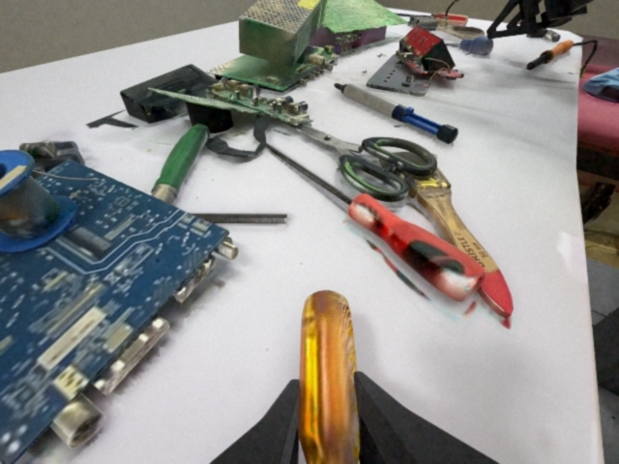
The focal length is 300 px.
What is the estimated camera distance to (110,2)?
108.0cm

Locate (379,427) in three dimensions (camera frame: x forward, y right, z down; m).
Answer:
(0.071, 0.016, 0.046)

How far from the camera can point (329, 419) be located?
0.304 feet

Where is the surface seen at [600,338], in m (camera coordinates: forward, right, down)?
(0.510, 0.490, 0.180)

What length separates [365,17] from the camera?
57.7cm

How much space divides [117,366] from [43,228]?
106 millimetres

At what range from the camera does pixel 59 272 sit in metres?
0.167

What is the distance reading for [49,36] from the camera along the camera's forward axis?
98.4 cm

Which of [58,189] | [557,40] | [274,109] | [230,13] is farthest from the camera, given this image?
[230,13]

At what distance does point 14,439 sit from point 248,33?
426 mm

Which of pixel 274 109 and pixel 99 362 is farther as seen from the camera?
pixel 274 109

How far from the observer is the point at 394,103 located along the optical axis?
1.147 ft

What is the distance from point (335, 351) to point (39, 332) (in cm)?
14.4

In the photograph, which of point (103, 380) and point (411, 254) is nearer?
point (103, 380)

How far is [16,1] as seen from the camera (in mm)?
895

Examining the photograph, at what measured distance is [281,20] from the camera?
385 millimetres

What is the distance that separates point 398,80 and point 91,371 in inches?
18.60
